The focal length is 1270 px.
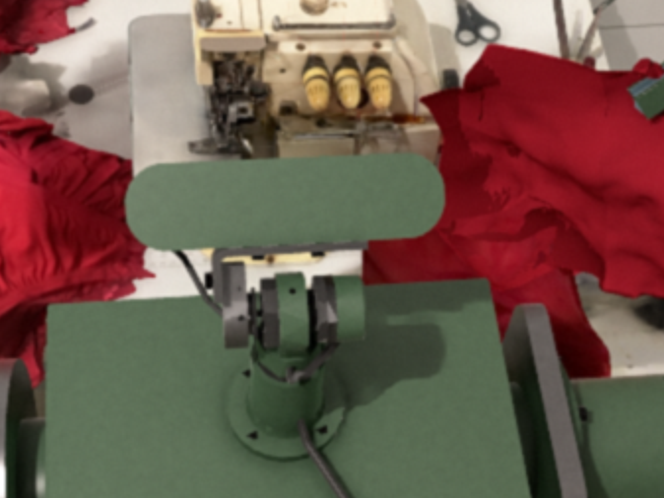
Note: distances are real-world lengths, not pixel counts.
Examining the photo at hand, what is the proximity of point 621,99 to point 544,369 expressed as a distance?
37.5 centimetres

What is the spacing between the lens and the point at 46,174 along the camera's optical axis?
1.205 metres

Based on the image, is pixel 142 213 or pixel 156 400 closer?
pixel 142 213

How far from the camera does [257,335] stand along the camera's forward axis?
63.6cm

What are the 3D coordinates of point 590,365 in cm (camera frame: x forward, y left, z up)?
(124.0, -25.5, -11.5)

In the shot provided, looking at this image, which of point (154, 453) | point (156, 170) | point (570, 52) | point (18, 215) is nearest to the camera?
point (156, 170)

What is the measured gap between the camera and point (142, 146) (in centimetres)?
123.7

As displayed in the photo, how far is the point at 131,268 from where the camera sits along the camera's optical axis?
49.89 inches

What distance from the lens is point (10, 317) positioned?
1.151m

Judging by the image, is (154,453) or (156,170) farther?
(154,453)

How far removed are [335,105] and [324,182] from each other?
0.625m

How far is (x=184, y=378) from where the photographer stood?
0.747m

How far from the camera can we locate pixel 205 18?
1176 mm

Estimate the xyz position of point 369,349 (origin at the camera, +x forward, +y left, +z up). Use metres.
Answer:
(0.764, -0.023, -0.060)

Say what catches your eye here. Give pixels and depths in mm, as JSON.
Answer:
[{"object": "scissors", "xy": [491, 34], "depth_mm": 1466}]

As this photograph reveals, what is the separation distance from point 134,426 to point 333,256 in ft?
1.926

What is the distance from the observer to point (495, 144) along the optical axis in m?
1.218

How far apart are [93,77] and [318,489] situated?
798 mm
